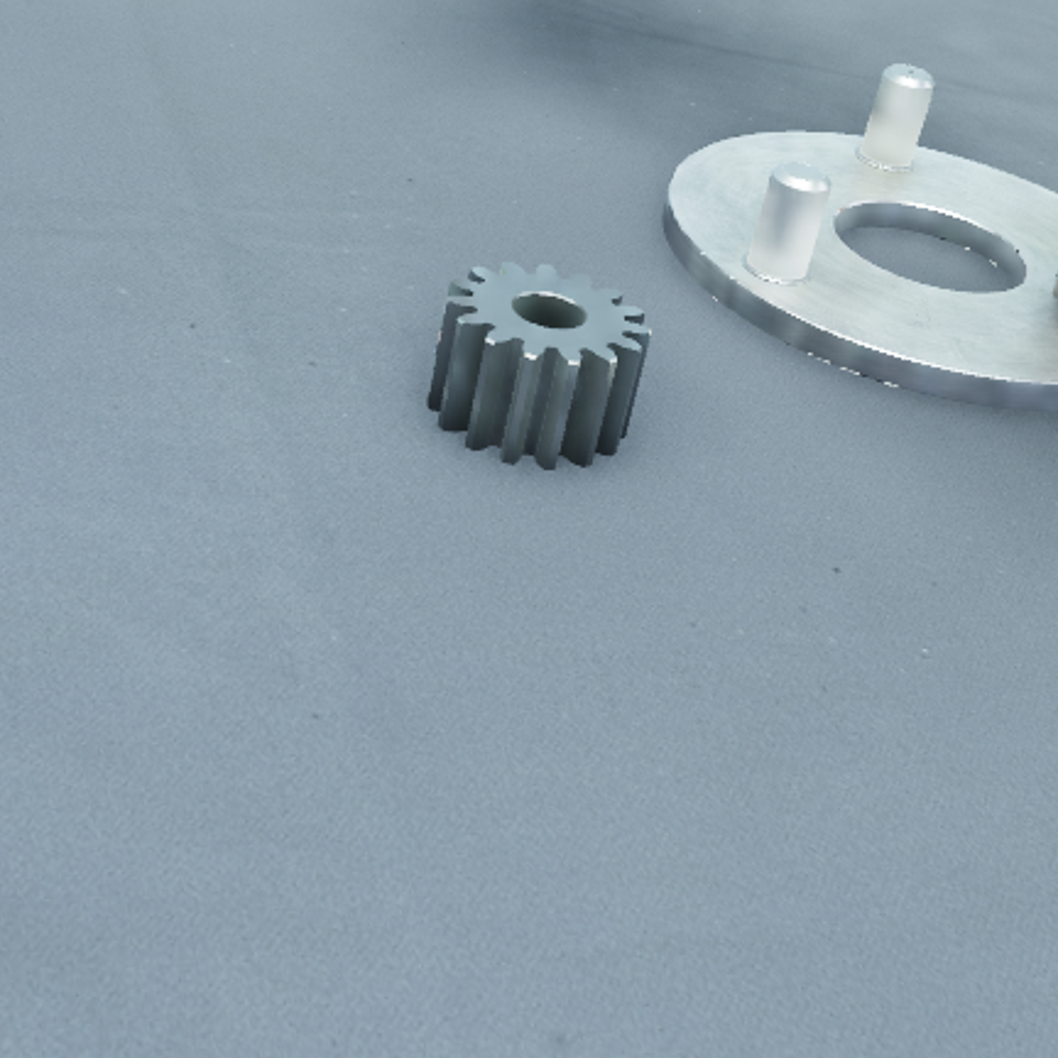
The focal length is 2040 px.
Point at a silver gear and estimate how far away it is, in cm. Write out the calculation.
Position in the image: (537, 329)
Endpoints: (438, 342), (636, 391)
Size in pixels = √((636 − 438)² + (391 − 342)²) = 204 px
True size ≈ 4.1 cm
Depth = focal length × true size ÷ size in pixels = 2040 × 4.1 ÷ 204 = 41.0 cm
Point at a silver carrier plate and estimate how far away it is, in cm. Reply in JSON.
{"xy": [787, 253], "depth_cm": 48.1}
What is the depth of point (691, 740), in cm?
34.5
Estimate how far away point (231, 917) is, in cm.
29.1
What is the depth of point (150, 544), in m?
0.363
